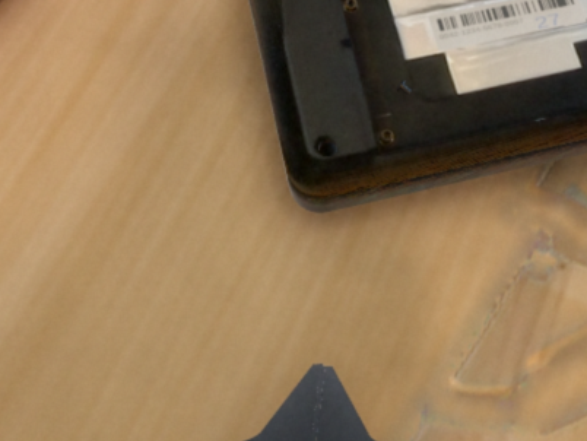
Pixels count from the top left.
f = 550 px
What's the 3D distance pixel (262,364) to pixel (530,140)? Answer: 9.9 cm.
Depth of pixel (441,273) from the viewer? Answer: 16.2 cm.
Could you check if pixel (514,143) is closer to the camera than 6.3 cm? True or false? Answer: False.
